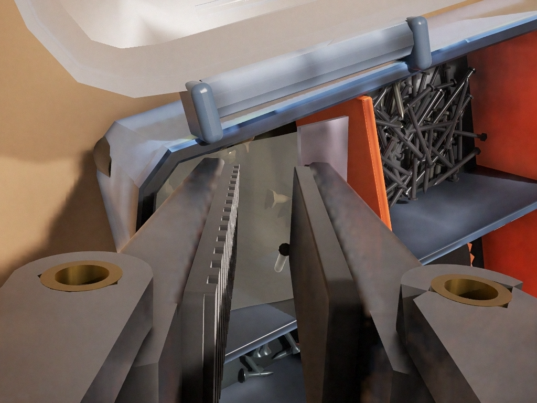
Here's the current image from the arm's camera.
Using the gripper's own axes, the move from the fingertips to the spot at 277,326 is 0.003 metres to the right, 0.027 metres down and 0.005 metres forward.
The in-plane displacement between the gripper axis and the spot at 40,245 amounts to 0.060 metres to the left and 0.019 metres down.
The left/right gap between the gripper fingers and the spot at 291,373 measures 0.009 metres to the right.
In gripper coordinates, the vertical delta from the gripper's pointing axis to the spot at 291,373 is 0.070 metres down.
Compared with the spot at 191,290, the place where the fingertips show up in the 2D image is higher.
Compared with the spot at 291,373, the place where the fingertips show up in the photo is higher.
